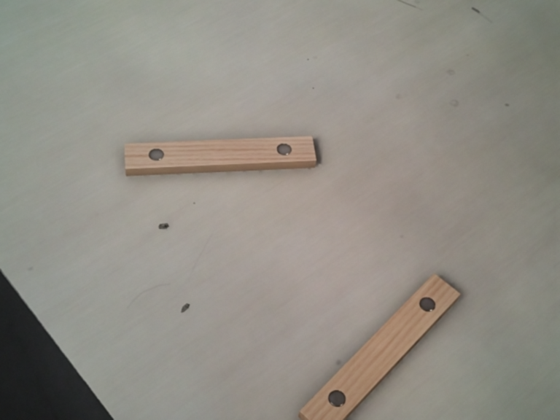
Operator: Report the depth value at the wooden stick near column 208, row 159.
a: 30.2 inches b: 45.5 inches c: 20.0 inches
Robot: c
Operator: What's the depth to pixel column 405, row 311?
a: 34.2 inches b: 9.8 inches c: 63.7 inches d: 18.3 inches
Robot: d
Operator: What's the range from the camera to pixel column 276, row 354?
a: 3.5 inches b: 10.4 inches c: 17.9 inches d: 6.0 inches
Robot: c
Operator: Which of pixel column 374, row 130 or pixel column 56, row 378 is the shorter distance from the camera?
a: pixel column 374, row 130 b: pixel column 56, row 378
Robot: b
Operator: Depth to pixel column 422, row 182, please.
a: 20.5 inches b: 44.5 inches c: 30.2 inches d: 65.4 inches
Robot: a
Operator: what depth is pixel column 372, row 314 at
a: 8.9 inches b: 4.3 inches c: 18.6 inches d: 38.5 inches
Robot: c
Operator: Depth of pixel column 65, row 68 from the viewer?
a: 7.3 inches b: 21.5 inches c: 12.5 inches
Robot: b
